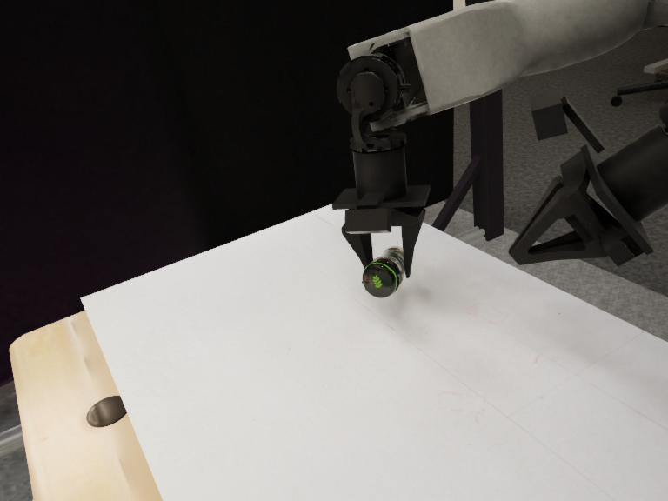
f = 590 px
### Looking at this photo, what's the depth of the spice jar at (387, 273) in cm? Tell me briefly.
Close to 63.5 cm.

### How far is the spice jar at (387, 273) away from pixel (626, 236) in cm? Tell me briefly.
Just about 25.1 cm.

### Of pixel (638, 170) and pixel (377, 227), is the latter farther from the camera?
Yes.

